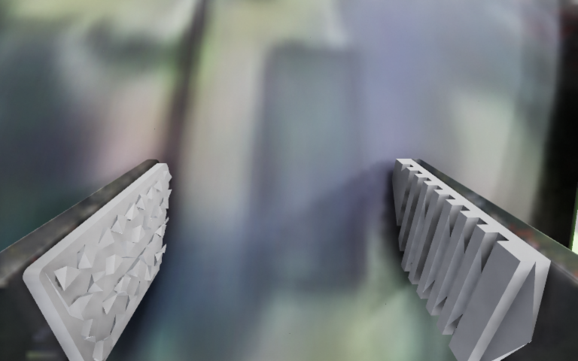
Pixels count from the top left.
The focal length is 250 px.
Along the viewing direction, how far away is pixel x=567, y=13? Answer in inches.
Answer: 4
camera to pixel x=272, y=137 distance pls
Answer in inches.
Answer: 3
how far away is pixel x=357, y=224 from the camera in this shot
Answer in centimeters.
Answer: 7
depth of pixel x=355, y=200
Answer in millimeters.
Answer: 67
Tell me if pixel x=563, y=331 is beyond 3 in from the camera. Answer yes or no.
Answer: no
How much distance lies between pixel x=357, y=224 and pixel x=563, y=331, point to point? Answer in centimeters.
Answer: 4
